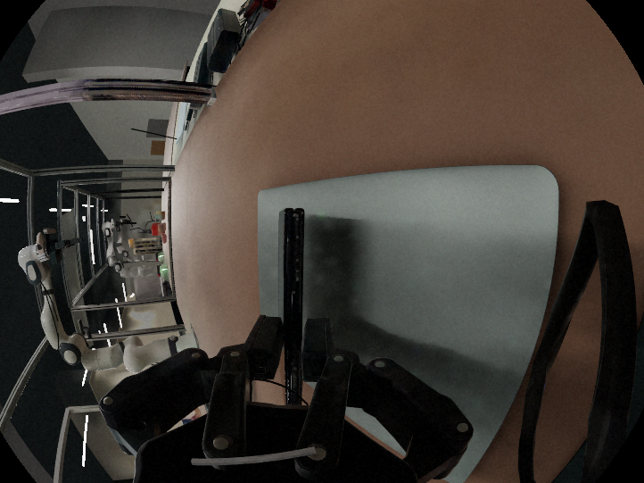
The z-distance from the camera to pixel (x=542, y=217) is 82 mm.
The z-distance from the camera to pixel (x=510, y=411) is 97 mm.
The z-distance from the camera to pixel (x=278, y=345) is 129 mm.
